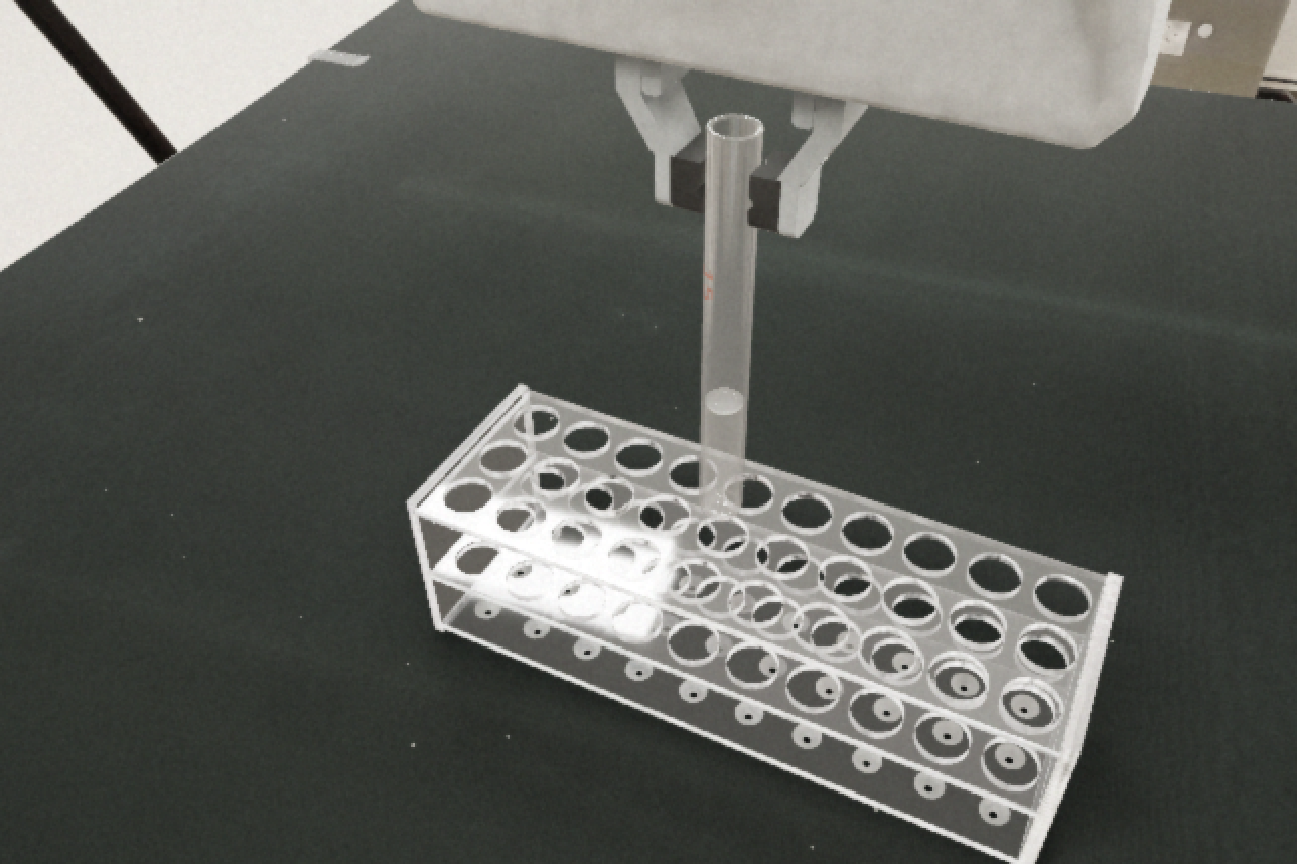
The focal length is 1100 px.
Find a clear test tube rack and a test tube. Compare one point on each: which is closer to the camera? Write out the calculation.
Clear test tube rack: pixel (699, 607), depth: about 38.1 cm
Test tube: pixel (736, 144), depth: about 29.6 cm
Depths: 29.6 < 38.1
Closer to the camera: test tube
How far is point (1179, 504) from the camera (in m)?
0.524
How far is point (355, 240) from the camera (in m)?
0.699
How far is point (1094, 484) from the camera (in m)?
0.534
